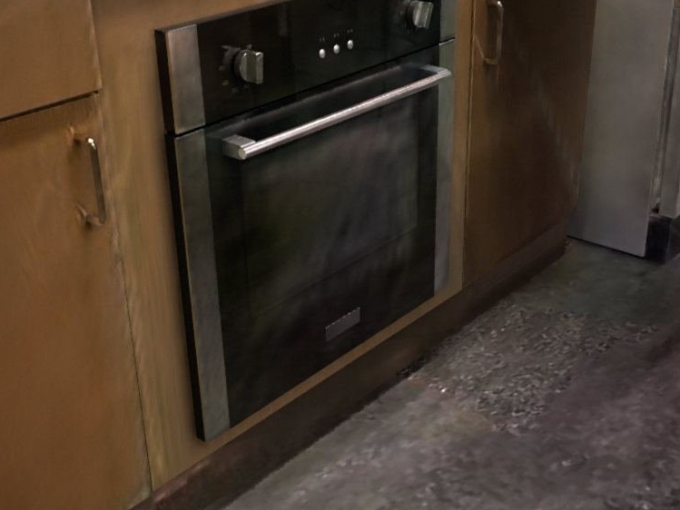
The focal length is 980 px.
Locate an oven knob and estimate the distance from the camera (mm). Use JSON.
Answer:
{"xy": [421, 12], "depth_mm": 1449}

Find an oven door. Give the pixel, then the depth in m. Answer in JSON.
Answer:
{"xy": [274, 302], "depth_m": 1.402}

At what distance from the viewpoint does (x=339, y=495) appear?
1.507m

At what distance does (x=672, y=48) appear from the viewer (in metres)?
1.989

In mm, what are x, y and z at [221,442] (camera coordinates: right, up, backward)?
(-175, -276, -1441)

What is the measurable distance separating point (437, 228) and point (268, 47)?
553 millimetres

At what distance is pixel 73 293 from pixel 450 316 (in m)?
0.926

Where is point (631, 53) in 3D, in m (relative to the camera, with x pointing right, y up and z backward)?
(0.609, 0.422, -2.042)

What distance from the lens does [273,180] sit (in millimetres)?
1329

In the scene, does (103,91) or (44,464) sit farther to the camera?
(44,464)

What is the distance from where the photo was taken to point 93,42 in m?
1.063

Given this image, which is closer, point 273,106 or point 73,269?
point 73,269

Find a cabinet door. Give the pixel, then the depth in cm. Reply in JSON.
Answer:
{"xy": [546, 69], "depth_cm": 188.2}

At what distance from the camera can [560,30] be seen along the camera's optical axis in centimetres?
188.3

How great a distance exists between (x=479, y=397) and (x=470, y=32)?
25.03 inches

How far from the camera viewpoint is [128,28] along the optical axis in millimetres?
1111

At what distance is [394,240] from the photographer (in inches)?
62.81

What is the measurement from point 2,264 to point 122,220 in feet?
0.543

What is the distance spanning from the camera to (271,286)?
1386 millimetres

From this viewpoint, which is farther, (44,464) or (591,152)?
(591,152)
